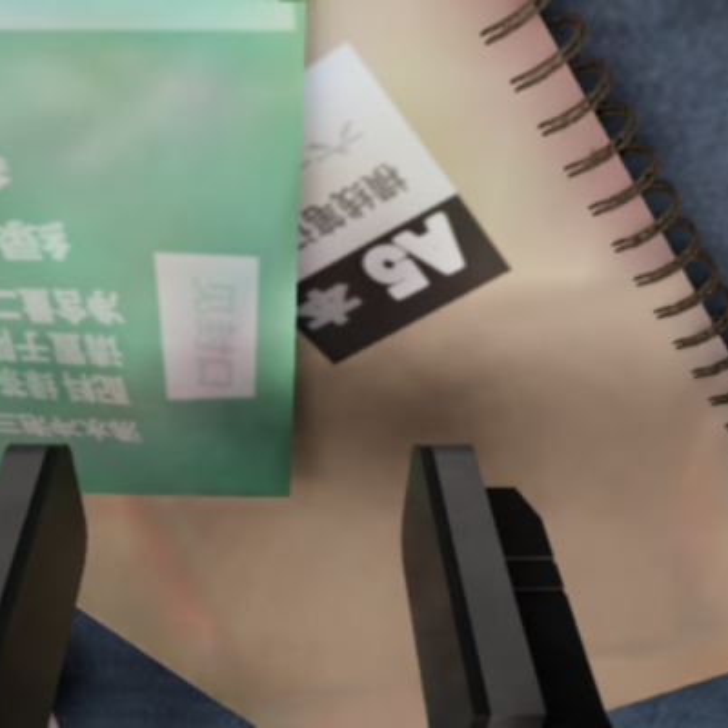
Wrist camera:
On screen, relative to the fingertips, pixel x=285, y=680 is lower.
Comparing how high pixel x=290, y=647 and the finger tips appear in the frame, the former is lower.
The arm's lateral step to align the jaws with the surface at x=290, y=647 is 8 mm right.
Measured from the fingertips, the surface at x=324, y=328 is 46 mm away.
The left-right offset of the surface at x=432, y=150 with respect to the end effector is 27 mm right.
